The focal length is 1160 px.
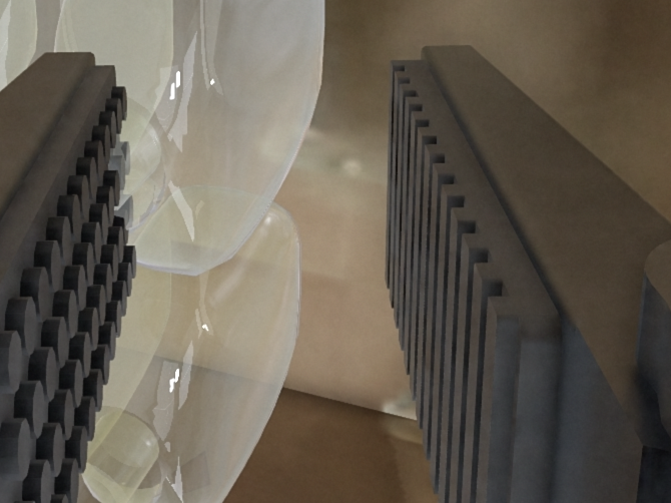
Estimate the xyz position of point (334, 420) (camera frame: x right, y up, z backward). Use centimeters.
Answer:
(0.0, -2.4, -16.6)

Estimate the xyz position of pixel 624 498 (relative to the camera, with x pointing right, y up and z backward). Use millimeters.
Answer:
(11, -10, -47)

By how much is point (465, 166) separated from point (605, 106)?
0.201 ft

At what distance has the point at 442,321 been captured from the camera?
7.5 cm

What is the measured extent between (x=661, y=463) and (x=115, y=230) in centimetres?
6.3

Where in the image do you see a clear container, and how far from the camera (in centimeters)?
(214, 92), 10.7 centimeters

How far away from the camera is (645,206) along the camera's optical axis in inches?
2.65

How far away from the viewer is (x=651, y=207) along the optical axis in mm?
67

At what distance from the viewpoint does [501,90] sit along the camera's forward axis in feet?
0.298

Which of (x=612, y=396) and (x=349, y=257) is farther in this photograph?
(x=349, y=257)

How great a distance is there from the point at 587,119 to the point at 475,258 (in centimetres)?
7.5

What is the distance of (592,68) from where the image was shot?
5.16 inches

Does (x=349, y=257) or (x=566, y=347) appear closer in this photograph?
(x=566, y=347)

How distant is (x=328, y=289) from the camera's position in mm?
159

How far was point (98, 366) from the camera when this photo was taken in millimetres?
88

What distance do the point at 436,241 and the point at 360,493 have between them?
83 millimetres

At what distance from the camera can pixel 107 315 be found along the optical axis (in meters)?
0.096
